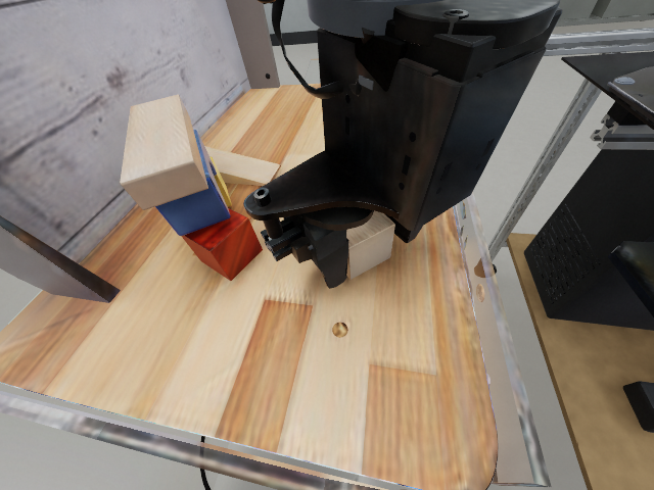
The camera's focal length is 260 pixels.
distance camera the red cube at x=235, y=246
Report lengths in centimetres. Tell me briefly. 14.8 centimeters or so.
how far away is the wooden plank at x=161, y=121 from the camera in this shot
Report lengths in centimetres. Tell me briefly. Roughly 13.6 centimeters from the viewpoint.
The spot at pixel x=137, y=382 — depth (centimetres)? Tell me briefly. Around 12.4 centimeters.
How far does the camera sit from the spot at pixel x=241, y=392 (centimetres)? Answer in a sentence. It's roughly 11.7 centimeters from the lens.
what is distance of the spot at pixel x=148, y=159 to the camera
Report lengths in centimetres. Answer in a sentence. Its depth is about 11.1 centimeters.
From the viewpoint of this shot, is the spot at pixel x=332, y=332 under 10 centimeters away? No.
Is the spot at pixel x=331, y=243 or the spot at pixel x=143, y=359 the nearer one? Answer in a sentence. The spot at pixel x=331, y=243 is closest.
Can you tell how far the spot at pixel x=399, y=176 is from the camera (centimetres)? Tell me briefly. Approximately 6.9 centimeters.
